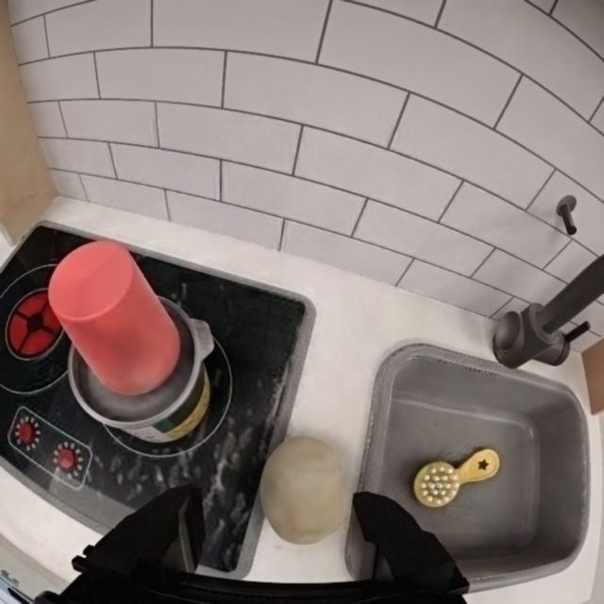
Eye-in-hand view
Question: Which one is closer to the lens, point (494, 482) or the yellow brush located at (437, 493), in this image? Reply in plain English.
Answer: Of point (494, 482) and the yellow brush located at (437, 493), the shallower in depth is the yellow brush located at (437, 493).

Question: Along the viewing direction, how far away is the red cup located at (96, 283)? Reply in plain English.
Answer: In camera coordinates, the red cup located at (96, 283) has a depth of 79 mm.

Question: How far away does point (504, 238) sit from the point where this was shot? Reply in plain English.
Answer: Point (504, 238) lies at roughly 180 mm from the camera.

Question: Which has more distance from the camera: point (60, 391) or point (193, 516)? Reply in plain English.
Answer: Looking at point (193, 516) and point (60, 391), the one further back is point (60, 391).

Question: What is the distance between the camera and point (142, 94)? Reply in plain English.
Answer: Judging by eye, point (142, 94) is 150 mm from the camera.

